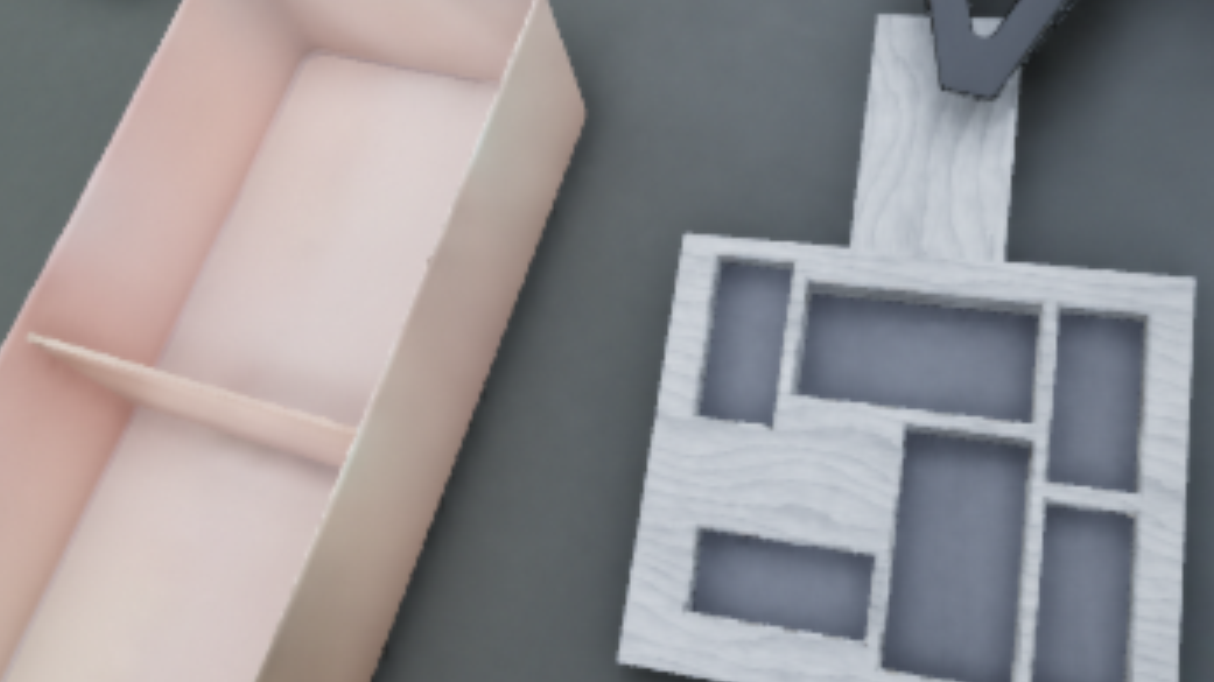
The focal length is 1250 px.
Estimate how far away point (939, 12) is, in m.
0.319
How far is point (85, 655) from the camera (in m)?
0.367
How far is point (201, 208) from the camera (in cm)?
41.0
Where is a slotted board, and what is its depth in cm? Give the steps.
Position in the image: (1002, 477)
Edge pixels: (668, 332), (1188, 413)
Apparent size = sqrt((1188 - 668)^2 + (413 - 332)^2) = 526 px
True size ≈ 13.2 cm
Distance from the camera = focal length * true size / apparent size = 1250 * 13.2 / 526 = 31.4 cm
